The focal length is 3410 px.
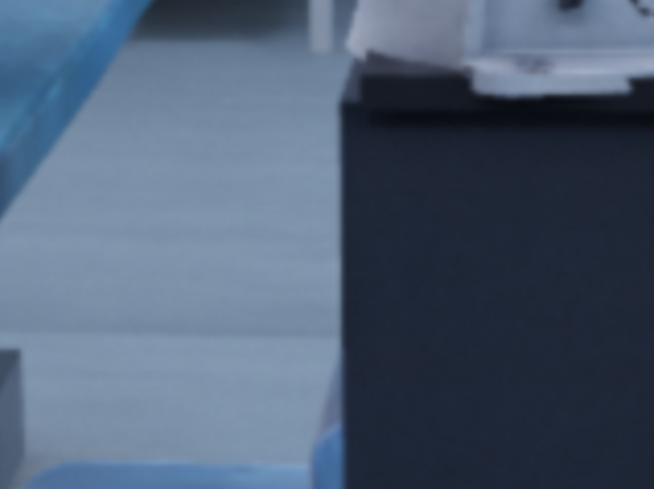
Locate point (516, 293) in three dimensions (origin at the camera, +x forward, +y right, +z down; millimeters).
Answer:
(1427, 79, 21)

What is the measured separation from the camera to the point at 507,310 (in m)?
1.429

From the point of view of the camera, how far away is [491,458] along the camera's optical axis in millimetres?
1447

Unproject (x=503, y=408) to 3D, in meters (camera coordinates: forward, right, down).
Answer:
(1.441, 0.074, 0.069)

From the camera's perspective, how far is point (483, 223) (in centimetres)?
142.0

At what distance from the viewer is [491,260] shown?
1.424 m

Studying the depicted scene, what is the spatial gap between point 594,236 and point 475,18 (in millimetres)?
105

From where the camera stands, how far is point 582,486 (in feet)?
4.748

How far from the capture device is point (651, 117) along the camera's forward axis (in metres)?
1.401

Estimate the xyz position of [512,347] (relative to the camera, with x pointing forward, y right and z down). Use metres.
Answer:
(1.433, 0.077, 0.043)

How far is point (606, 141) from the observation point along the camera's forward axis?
1406mm

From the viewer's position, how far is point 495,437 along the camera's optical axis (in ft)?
4.739

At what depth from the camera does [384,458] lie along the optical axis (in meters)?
1.451
